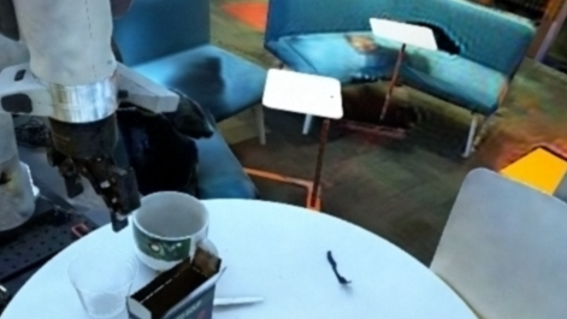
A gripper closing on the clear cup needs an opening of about 90 millimeters.
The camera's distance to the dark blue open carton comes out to 631 millimeters.
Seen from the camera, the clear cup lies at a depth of 813 millimeters.
